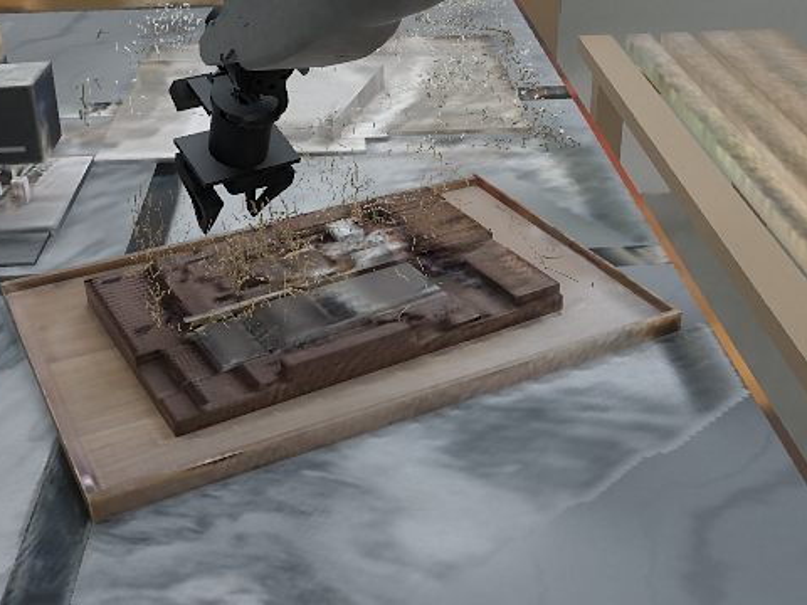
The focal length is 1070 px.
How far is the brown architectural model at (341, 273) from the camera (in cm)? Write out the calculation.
Physical size: about 43.9 cm
Edges: (117, 349), (484, 226)
Size in pixels = sqrt((484 - 117)^2 + (349 - 226)^2) = 387 px
Distance = focal length * physical size / size in pixels = 1070 * 43.9 / 387 = 121.4 cm
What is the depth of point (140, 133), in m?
1.638
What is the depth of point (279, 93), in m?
0.937
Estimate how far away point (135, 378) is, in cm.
104.7
